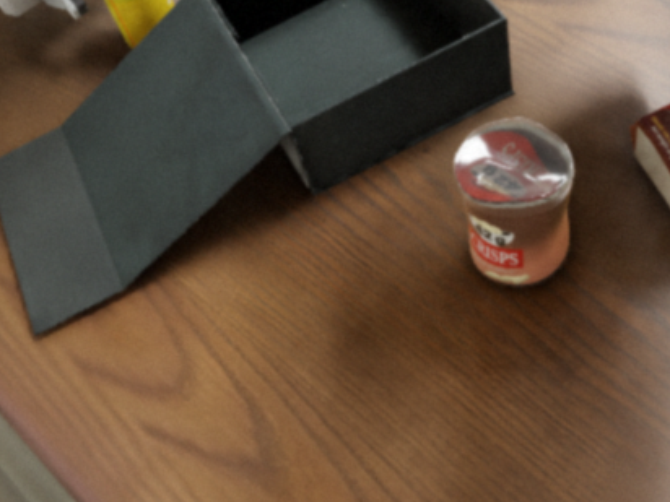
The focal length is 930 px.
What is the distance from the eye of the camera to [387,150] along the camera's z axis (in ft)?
2.42

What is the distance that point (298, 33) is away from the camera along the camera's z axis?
83.3cm

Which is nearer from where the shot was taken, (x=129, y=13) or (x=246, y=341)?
(x=246, y=341)

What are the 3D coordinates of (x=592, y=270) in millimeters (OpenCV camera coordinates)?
(176, 13, 654)

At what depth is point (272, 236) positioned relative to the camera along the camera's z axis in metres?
0.72

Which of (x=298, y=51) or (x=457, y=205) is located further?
(x=298, y=51)

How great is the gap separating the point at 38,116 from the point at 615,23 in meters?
0.52

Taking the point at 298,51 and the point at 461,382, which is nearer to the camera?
the point at 461,382

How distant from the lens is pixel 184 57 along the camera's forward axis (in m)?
0.76

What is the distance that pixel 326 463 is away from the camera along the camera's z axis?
0.62 meters

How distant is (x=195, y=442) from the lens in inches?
25.27

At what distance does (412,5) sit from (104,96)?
28.3 cm

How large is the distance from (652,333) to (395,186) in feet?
0.71

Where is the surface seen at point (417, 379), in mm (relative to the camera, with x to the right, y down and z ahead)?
(55, 86, 636)

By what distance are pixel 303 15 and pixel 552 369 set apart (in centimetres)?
40.5

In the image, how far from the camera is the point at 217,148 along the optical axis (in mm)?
703

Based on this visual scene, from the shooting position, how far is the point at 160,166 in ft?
2.40
